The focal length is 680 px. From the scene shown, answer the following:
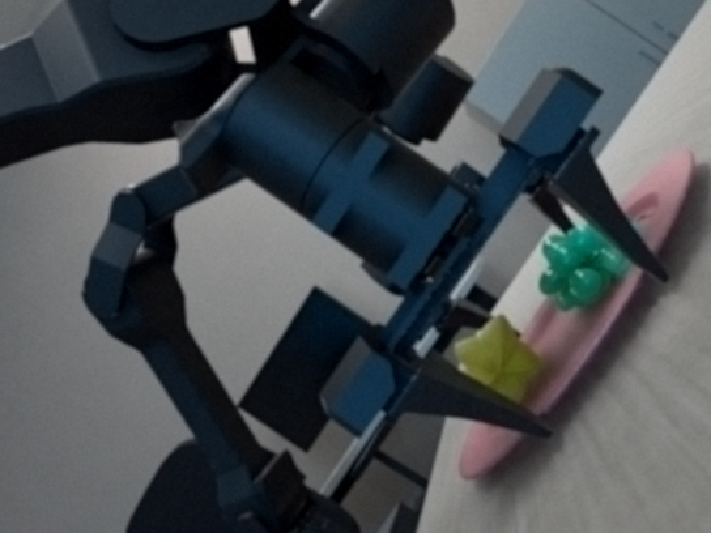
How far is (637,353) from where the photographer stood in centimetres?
28.8

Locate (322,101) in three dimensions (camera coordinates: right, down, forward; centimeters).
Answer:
(-1.2, -7.3, 31.4)

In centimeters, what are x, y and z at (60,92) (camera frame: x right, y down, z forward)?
(-12.4, -7.4, 31.7)

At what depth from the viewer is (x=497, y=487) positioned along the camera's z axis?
0.374 metres

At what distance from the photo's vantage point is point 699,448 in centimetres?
18.2

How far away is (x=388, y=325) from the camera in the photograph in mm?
325

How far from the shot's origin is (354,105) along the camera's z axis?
34.8 cm

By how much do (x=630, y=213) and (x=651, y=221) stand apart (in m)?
0.063

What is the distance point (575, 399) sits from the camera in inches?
13.22

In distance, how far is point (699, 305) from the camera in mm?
252

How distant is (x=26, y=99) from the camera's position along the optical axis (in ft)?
1.041

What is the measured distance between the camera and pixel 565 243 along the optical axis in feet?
1.357

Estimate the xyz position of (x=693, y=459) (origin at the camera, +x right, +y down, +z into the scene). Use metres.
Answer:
(0.098, 0.056, 0.182)
